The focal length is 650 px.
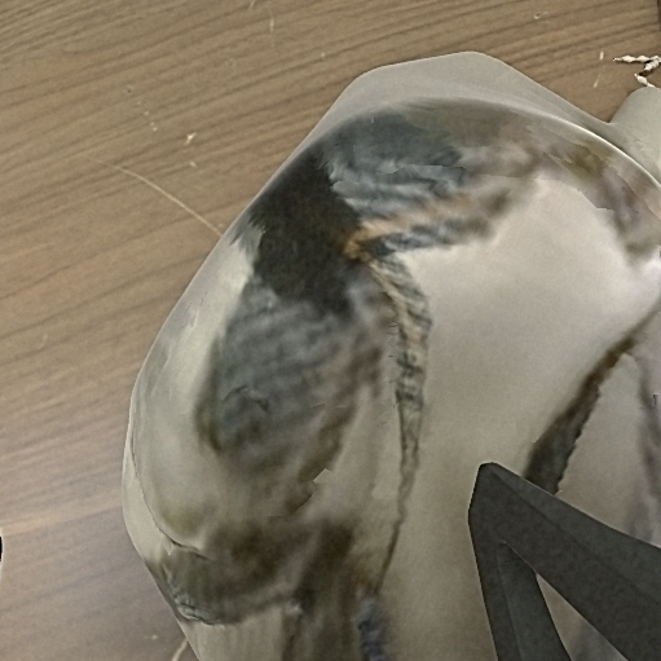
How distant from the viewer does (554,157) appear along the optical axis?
137 millimetres

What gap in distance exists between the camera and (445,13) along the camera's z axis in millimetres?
271

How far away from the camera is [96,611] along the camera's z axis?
0.697ft

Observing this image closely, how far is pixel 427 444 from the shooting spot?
16.2 centimetres

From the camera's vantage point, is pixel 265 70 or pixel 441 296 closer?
pixel 441 296

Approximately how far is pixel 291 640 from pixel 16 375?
15.0 centimetres

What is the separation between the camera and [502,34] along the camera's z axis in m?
0.271

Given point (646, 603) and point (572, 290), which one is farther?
point (572, 290)

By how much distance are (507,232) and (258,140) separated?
142 mm

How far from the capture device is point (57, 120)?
0.817 feet

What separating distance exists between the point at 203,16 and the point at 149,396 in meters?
0.190

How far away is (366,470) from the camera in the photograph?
6.54 inches

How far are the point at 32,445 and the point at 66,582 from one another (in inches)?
2.11

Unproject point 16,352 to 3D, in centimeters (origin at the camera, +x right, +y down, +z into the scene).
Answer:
(-12.0, 1.0, 22.9)

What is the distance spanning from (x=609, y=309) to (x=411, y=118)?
6.5 centimetres

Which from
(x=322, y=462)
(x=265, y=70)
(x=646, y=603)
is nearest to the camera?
(x=646, y=603)

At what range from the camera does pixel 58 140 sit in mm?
247

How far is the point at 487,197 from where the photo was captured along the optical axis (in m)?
0.140

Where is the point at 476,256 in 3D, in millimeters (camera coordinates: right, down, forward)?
(33, -16, 145)

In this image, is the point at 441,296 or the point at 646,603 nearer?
the point at 646,603

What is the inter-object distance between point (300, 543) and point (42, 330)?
0.455 feet

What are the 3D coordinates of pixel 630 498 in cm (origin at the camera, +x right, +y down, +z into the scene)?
(6.9, 3.8, 13.5)

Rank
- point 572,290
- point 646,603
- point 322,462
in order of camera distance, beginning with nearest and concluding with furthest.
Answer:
1. point 646,603
2. point 572,290
3. point 322,462
